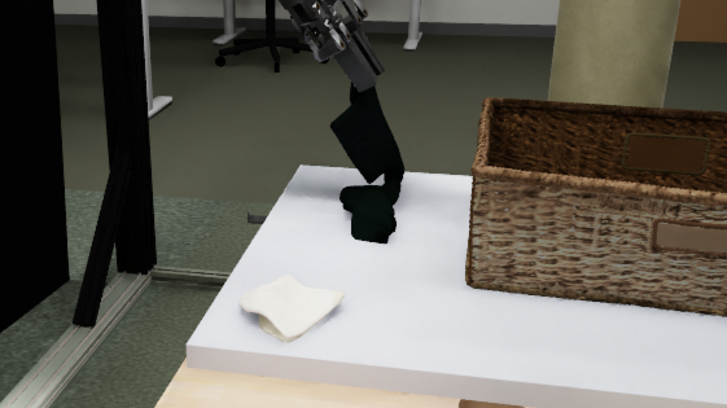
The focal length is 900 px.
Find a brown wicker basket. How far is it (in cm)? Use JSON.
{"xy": [684, 241], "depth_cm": 73.7}
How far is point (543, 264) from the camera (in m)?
0.786
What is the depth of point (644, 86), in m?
1.216
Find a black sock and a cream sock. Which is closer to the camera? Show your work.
Black sock: pixel (366, 124), depth: about 100.1 cm
Cream sock: pixel (285, 297), depth: about 77.4 cm
Depths: 77.4 < 100.1
Closer: cream sock
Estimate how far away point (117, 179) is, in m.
2.142
